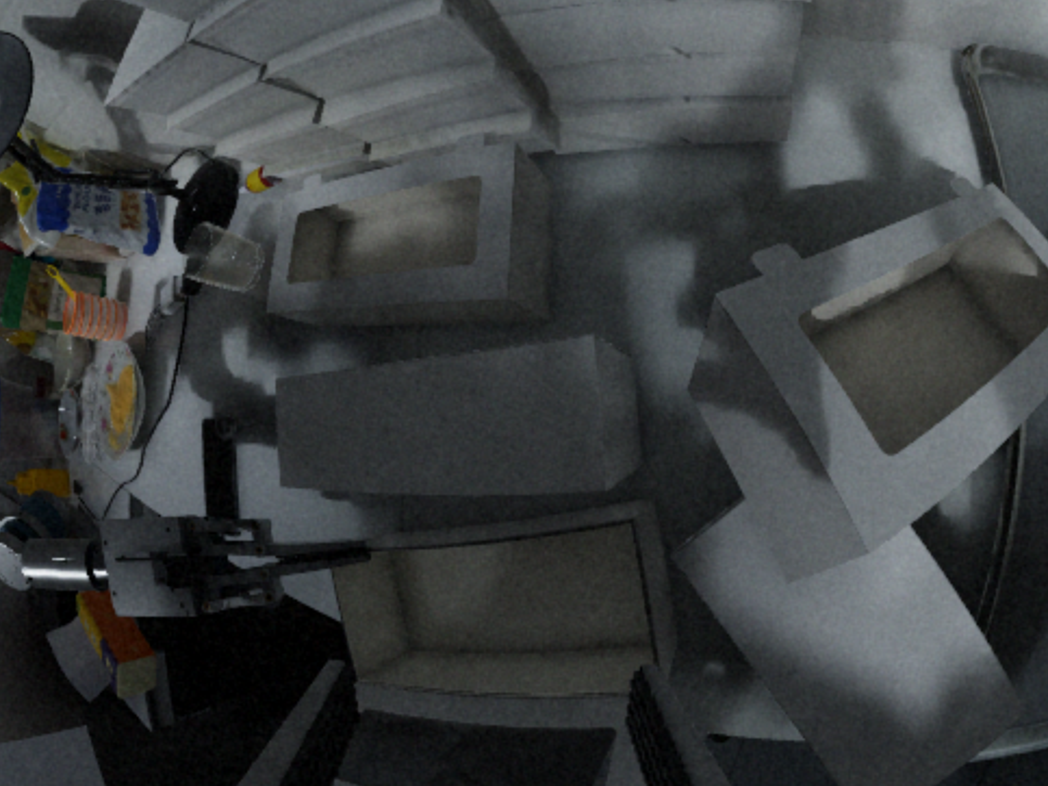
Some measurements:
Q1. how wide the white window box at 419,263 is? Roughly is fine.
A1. 14 cm.

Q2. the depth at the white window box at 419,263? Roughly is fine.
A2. 38 cm.

